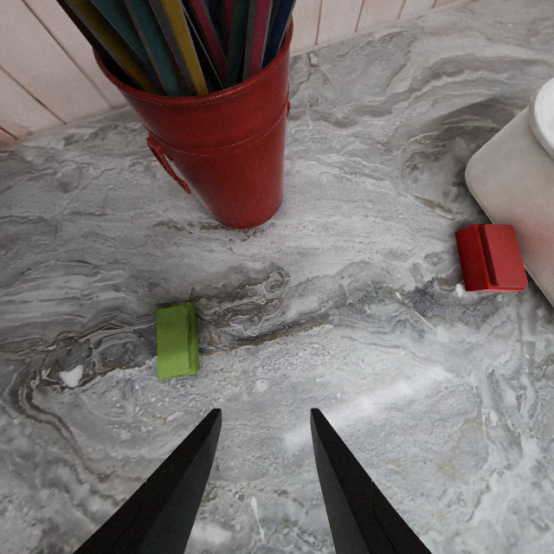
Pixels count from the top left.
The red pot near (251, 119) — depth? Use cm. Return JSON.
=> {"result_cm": 8.5}
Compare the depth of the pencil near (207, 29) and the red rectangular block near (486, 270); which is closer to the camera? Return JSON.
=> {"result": "pencil"}
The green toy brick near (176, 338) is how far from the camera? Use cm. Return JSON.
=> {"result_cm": 14.8}
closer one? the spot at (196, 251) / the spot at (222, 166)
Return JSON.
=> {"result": "spot at (222, 166)"}
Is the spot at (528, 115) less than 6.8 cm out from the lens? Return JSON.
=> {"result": false}
